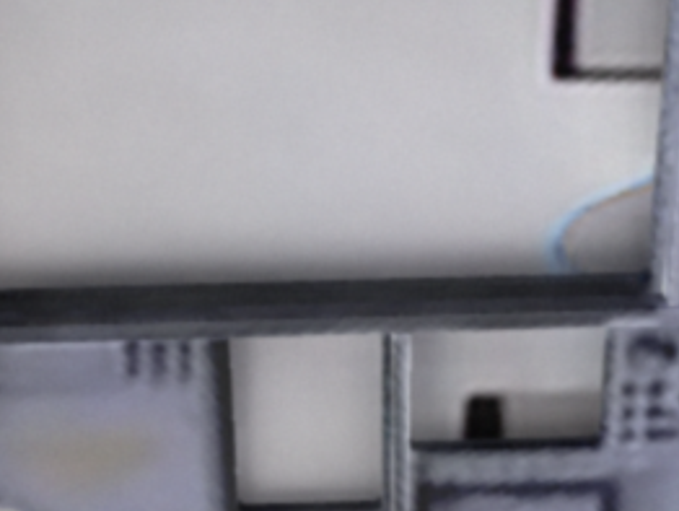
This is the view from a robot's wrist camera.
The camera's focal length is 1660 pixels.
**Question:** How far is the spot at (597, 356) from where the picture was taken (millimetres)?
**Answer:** 134 millimetres

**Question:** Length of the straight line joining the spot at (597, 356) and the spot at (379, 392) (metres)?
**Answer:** 0.018 metres

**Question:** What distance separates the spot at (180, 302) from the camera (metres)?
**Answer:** 0.129 metres

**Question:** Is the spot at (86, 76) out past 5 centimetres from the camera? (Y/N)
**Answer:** Y

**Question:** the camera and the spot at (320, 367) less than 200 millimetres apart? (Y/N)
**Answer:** Y

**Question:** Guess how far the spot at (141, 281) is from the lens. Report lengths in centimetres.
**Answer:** 12.9 centimetres

